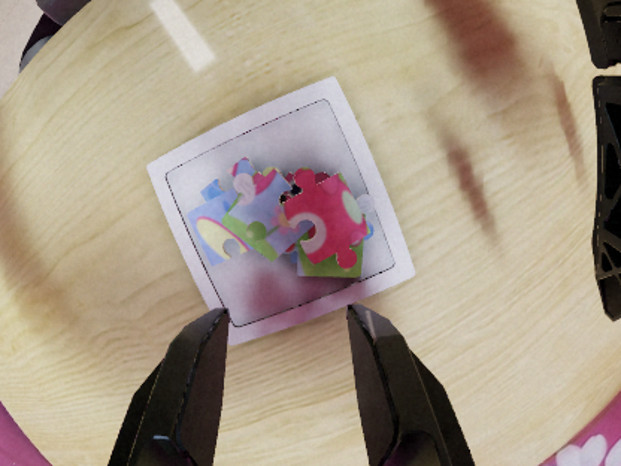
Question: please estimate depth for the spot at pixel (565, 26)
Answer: 12.5 cm

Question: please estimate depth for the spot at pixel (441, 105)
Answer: 13.8 cm

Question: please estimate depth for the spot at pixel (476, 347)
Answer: 16.1 cm

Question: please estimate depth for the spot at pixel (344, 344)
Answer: 15.9 cm

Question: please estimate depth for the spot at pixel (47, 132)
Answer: 13.5 cm

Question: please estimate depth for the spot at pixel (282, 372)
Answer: 16.2 cm

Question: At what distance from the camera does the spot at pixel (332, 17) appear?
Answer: 12.9 cm

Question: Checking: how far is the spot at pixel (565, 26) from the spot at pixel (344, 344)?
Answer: 28.5 cm

